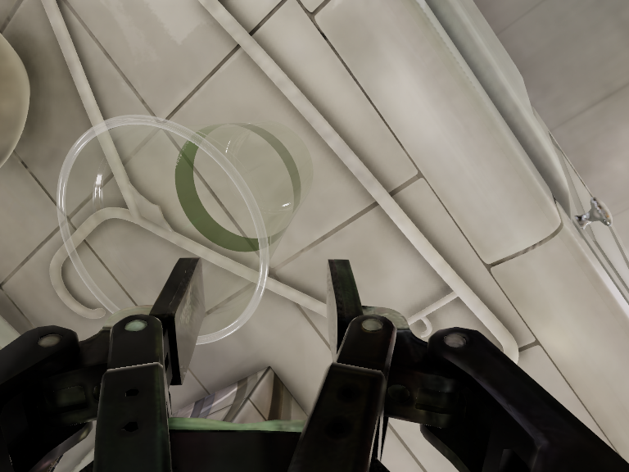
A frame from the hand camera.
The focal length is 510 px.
- From the camera, how far is the surface at (240, 66)?
- roughly 10.9 inches
- Is it the case that the surface at (586, 228) is closer to the camera than the clear cup at (171, 206)? (Y/N)
- N
- the depth at the surface at (375, 142)?
- roughly 10.6 inches
- Tell me the distance between the camera and the surface at (296, 56).
- roughly 10.5 inches
- the depth at the surface at (441, 315)?
- roughly 11.6 inches
- How far does the surface at (8, 280) lie from the point of view of this shot?
- roughly 16.1 inches
- Checking: how far is the clear cup at (171, 206) from the surface at (8, 280)?
- roughly 9.1 inches
- Estimate how far from the lens the surface at (27, 241) is.
- roughly 15.1 inches
